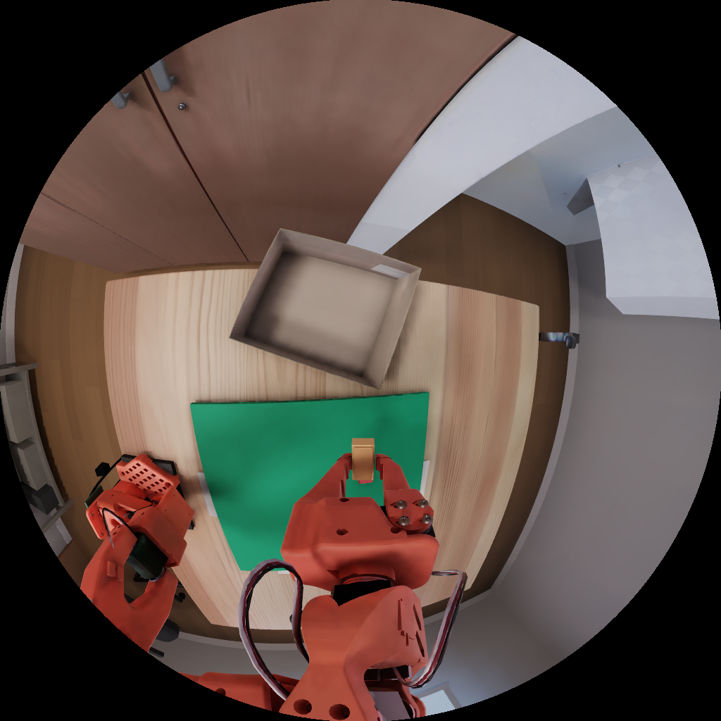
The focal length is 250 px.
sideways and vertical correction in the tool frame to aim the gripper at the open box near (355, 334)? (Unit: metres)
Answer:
It's 0.015 metres left and 0.080 metres up.
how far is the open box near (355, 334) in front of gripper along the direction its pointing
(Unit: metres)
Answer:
0.089 metres in the pointing direction.
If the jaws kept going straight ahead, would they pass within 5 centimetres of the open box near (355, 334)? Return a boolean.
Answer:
False
